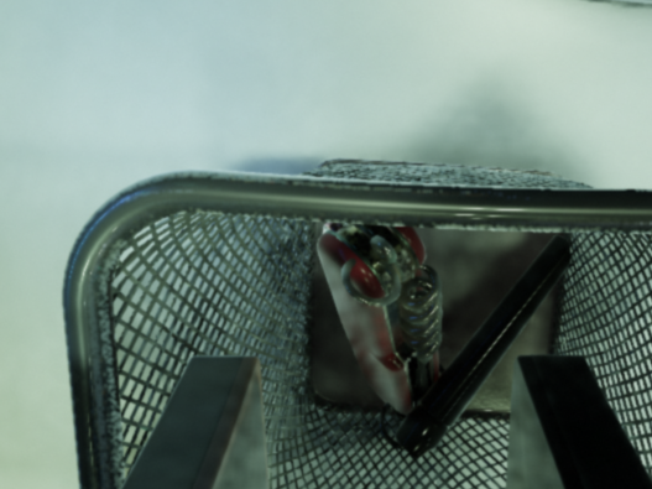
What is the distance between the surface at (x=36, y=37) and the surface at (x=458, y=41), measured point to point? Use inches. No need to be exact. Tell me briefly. Between the surface at (x=36, y=37) and the surface at (x=458, y=41), the distance is 4 in.
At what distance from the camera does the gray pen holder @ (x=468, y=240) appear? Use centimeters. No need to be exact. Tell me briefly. In camera coordinates, the gray pen holder @ (x=468, y=240) has a depth of 9 cm.
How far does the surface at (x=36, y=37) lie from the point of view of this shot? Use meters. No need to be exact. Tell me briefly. The range from the camera to the surface at (x=36, y=37) is 0.21 m.
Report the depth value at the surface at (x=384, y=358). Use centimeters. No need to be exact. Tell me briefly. In camera coordinates, the surface at (x=384, y=358) has a depth of 16 cm.
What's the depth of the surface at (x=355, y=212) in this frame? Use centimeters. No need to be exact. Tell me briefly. The distance between the lens and the surface at (x=355, y=212) is 9 cm.
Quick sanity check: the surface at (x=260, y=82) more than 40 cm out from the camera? nope
